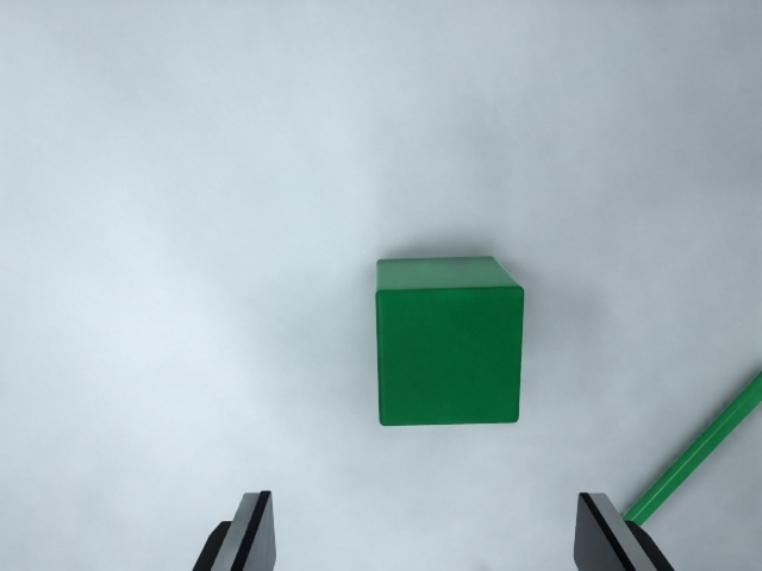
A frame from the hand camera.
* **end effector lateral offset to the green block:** Right: 0.6 cm.
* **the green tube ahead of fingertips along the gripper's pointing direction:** 7.9 cm.
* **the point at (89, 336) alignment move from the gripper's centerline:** Left: 13.7 cm / up: 2.3 cm.
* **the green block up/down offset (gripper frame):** Up: 4.9 cm.
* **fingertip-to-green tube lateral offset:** Right: 11.5 cm.
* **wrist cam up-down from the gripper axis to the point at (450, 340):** Up: 3.7 cm.
